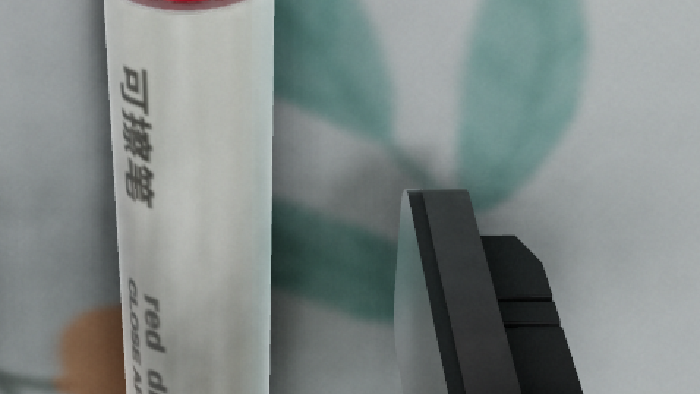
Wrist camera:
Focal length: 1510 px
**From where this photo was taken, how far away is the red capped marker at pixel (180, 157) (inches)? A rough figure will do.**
The camera is 6 inches from the red capped marker at pixel (180, 157).

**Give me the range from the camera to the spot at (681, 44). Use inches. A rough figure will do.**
I'd say 7 inches.

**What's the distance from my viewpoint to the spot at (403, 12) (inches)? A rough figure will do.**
Roughly 7 inches from the viewpoint.

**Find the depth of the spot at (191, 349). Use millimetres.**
That's 169 millimetres.

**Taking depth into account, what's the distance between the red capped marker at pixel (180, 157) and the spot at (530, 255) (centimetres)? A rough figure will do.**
Around 4 centimetres.

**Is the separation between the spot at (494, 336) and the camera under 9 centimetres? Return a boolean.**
false

